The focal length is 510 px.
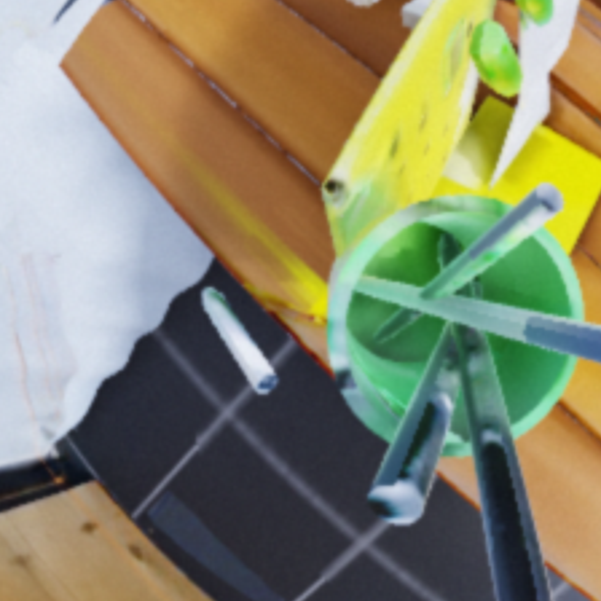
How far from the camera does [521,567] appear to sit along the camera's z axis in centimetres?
8.9

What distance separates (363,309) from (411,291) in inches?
1.98

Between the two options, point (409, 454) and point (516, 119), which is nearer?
point (409, 454)

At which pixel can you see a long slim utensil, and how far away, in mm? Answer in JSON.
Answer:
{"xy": [486, 403], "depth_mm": 125}

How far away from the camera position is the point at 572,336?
95 mm

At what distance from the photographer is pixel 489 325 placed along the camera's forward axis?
119mm

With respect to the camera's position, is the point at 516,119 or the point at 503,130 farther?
the point at 503,130

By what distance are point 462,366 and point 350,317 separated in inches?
2.67

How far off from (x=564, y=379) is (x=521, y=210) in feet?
0.207

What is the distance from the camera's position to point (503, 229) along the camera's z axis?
10.2 centimetres

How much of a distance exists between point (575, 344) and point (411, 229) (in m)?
0.110

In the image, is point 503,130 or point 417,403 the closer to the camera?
point 417,403

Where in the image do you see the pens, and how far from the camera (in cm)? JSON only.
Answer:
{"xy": [481, 250], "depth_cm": 11.1}

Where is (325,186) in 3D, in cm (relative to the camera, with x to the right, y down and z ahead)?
(0.6, -2.8, 12.6)

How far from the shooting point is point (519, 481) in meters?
0.106

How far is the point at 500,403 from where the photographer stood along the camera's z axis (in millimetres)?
125

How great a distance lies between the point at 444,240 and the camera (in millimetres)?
189

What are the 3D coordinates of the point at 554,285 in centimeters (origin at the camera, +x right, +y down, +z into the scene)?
(7.3, -0.4, 13.4)

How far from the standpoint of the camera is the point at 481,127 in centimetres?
27.7
